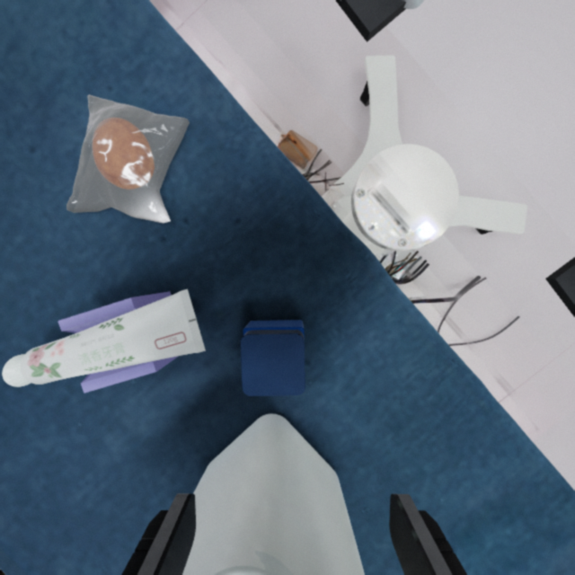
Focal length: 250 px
(1) Which has more distance from the camera: the white tube at pixel (165, 328) or the spot at pixel (122, 523)?
Solution: For the spot at pixel (122, 523) versus the white tube at pixel (165, 328), the deeper object is the spot at pixel (122, 523).
(2) If I'm looking through this camera, how far away is the spot at pixel (55, 525)? Answer in centimetres.
Solution: The spot at pixel (55, 525) lies at roughly 31.7 cm from the camera.
(3) Tell me how far into the scene the brown snack at pixel (127, 141) sits, measured from the camera. Answer in centimetres.
Solution: Along the camera's viewing axis, the brown snack at pixel (127, 141) is 25.5 cm out.
(4) Need depth of the spot at pixel (449, 475) from the camera. Answer in centimetres.
Solution: Measured from the camera, the spot at pixel (449, 475) is 30.0 cm away.
